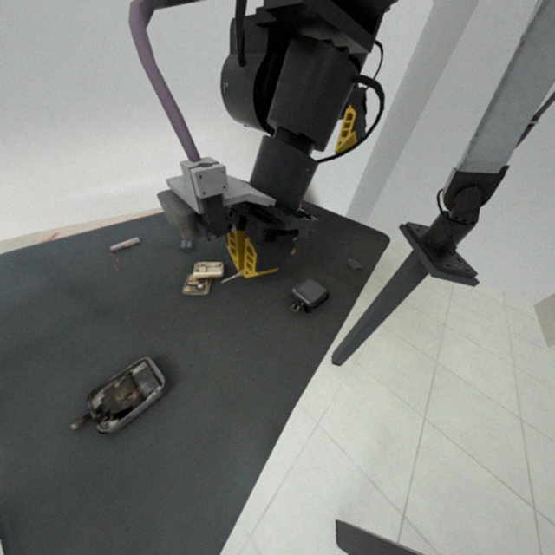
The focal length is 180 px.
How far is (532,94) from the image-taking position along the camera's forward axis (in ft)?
0.81

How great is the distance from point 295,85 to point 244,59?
0.06 meters

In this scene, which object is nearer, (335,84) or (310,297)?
(335,84)

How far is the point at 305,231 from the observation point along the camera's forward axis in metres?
0.18

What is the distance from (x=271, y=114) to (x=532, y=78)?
379 mm

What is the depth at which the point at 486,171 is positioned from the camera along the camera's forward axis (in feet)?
0.97

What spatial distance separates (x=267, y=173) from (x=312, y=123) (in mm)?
49

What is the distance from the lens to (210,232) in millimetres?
129

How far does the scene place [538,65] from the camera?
235 millimetres

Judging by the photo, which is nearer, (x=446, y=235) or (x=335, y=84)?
(x=335, y=84)

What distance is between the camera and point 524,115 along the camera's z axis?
0.26 metres

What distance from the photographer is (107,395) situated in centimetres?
14.5

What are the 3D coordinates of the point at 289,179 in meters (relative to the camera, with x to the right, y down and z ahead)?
(0.010, -0.085, 0.158)

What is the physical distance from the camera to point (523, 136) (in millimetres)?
283

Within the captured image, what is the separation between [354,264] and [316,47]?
276 millimetres

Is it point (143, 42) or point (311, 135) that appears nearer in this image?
point (143, 42)

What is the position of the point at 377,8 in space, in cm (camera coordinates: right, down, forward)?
(6.7, -18.1, 12.2)
